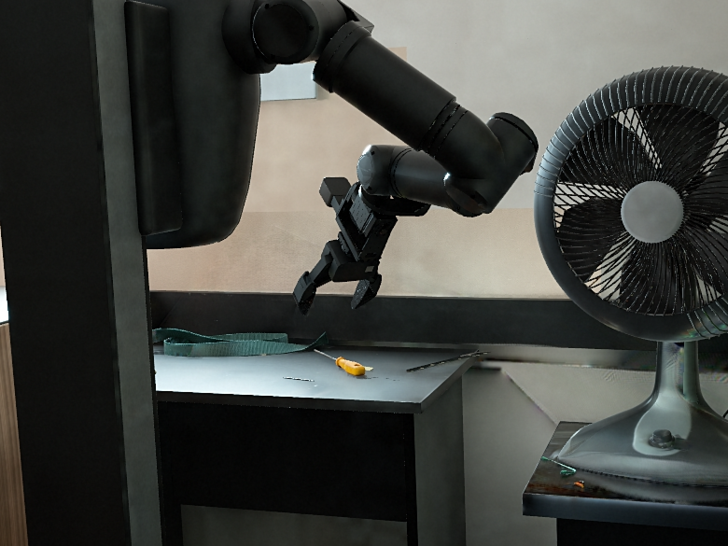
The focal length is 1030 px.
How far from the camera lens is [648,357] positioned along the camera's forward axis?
1828 mm

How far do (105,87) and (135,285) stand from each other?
23.7 cm

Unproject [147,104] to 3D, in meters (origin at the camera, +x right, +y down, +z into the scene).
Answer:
(-0.260, -0.203, 1.251)

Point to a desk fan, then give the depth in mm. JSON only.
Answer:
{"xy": [669, 198], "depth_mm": 1460}

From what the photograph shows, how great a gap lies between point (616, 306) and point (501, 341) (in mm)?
378

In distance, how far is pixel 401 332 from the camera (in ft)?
6.414

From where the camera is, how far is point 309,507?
79.20 inches

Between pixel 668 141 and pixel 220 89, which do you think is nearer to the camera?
pixel 220 89

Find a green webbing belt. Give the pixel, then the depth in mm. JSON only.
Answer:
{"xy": [227, 344], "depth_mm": 1940}

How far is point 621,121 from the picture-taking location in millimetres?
1790

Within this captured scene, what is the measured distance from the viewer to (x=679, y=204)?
1.457 metres

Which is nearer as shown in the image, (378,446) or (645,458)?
(645,458)

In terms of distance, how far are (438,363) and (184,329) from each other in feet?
1.943

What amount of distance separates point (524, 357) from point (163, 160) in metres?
0.875

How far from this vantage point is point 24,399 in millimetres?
1263

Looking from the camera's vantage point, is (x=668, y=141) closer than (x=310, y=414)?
Yes

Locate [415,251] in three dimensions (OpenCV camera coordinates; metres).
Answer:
(0.098, -0.041, 1.945)

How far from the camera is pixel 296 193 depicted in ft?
6.595

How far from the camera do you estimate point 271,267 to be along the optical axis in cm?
204.9
